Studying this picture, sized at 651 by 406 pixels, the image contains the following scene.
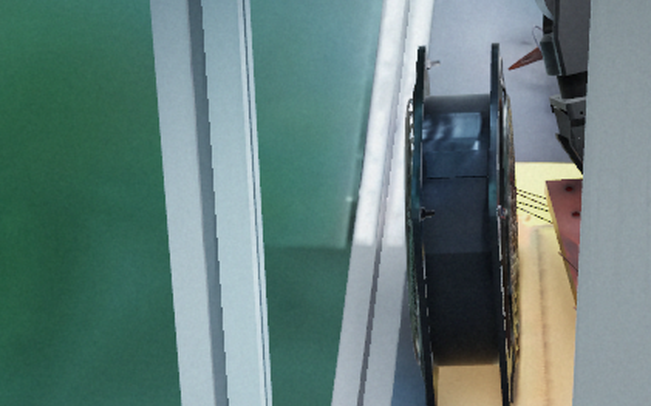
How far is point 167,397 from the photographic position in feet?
8.36

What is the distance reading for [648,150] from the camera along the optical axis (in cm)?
133.0

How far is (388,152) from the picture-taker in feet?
9.08

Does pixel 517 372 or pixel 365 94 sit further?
pixel 365 94

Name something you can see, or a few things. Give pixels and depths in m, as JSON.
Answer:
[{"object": "black fan", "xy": [443, 249], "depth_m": 2.411}]

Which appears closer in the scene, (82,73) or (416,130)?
(416,130)

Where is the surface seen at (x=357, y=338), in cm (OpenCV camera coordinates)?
(2.5, 10.4, 258.0)

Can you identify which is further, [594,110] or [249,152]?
[249,152]

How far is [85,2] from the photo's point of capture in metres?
2.94

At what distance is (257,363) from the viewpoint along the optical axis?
5.333 feet

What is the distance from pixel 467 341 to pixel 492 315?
0.110 feet

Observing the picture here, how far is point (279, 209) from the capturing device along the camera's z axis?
2.71 m

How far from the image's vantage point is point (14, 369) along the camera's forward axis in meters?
2.58

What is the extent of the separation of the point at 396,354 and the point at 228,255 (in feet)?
3.26

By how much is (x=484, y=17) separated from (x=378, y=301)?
38.0cm

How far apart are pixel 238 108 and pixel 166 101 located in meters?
0.03

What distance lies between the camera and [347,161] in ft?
9.05

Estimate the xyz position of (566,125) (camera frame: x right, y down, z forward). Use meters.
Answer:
(0.184, -0.059, 2.577)
